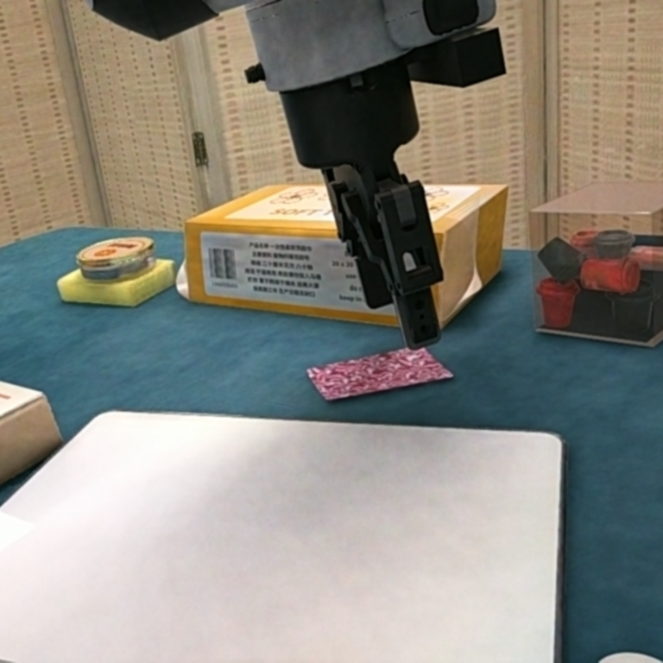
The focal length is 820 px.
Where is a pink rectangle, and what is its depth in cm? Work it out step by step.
Position in the image: (374, 367)
Edge pixels: (315, 384), (437, 361)
Apparent size = √((437 − 315)² + (384 − 361)²) = 124 px
True size ≈ 8.4 cm
Distance from the camera = focal length × true size ÷ apparent size = 820 × 8.4 ÷ 124 = 55.5 cm
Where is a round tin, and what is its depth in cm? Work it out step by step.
Position in the image: (128, 269)
Edge pixels: (82, 275), (156, 260)
Apparent size = √((156 − 82)² + (275 − 260)²) = 76 px
True size ≈ 7.3 cm
Distance from the camera = focal length × true size ÷ apparent size = 820 × 7.3 ÷ 76 = 78.8 cm
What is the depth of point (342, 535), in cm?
38.4
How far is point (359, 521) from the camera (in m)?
0.392
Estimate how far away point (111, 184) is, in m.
1.581
